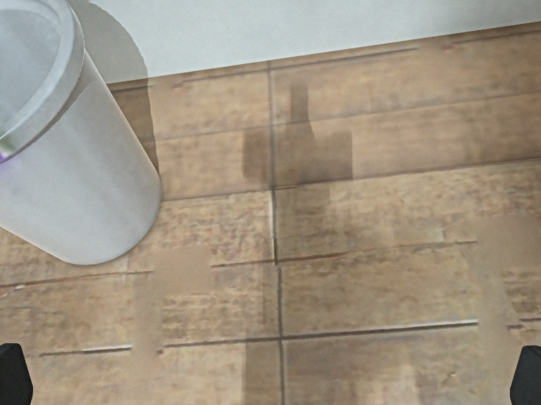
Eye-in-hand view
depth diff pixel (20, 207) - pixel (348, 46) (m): -0.366
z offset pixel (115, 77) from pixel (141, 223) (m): 0.200
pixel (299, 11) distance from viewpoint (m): 1.048
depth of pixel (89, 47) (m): 1.116
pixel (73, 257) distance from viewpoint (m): 0.982
